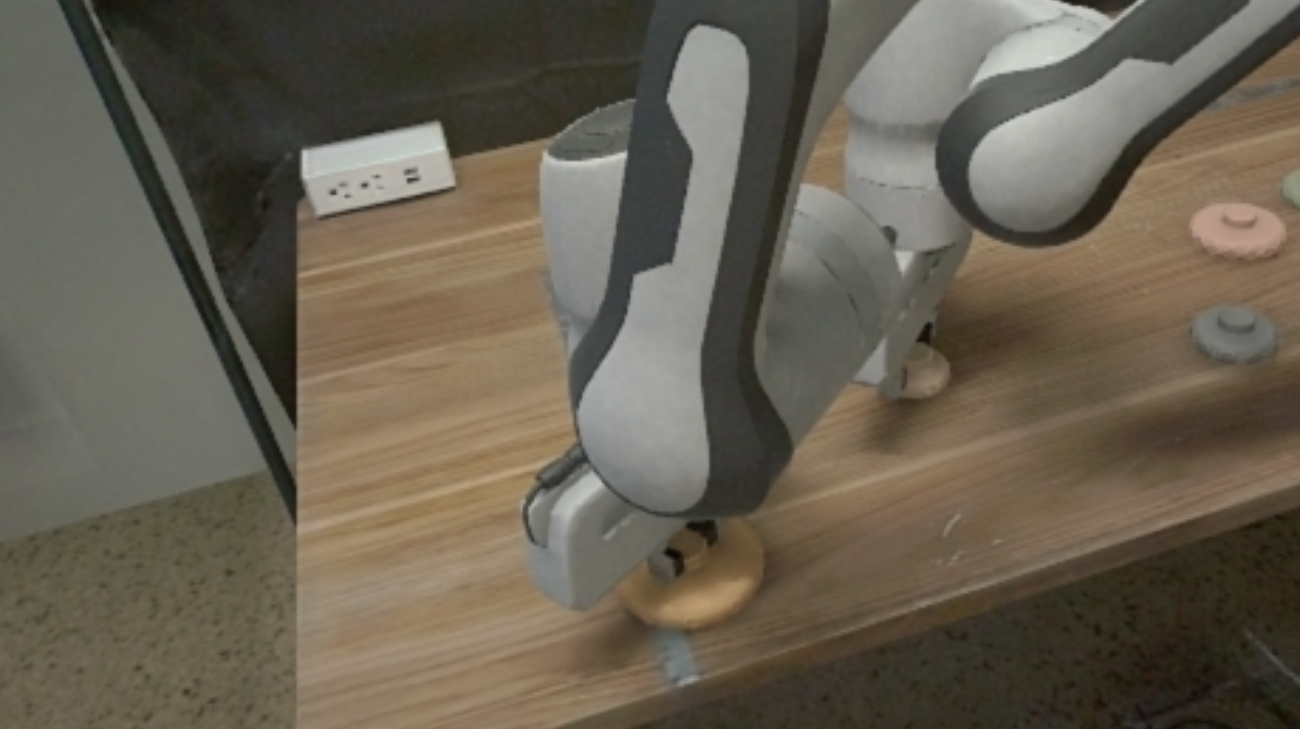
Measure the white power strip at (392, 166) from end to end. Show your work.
Physical size: about 13.8 cm
Edge pixels: (305, 186), (449, 154)
Size in the image = sqrt((449 - 305)^2 + (186 - 154)^2) = 148 px
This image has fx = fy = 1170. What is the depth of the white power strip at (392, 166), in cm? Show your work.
Depth = focal length * physical size / size in the image = 1170 * 13.8 / 148 = 109.1 cm
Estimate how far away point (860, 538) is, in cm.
74.5
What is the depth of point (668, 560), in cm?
69.2
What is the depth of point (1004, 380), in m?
0.859
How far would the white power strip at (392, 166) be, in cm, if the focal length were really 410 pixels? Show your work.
Depth = focal length * physical size / size in the image = 410 * 13.8 / 148 = 38.2 cm
